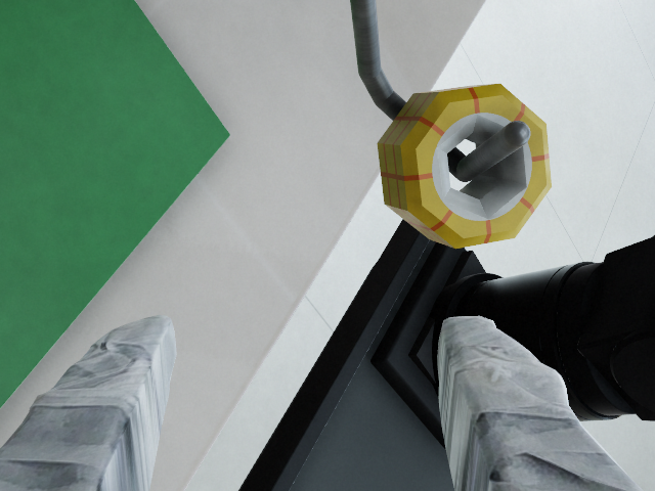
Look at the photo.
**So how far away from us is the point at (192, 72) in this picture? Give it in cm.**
32.5 cm

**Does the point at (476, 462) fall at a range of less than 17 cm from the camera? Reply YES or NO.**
YES

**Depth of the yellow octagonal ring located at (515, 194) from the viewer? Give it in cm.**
16.7 cm

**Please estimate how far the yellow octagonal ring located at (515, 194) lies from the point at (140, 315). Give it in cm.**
16.5 cm

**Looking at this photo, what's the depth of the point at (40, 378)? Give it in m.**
0.272 m

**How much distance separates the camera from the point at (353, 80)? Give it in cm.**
38.8 cm

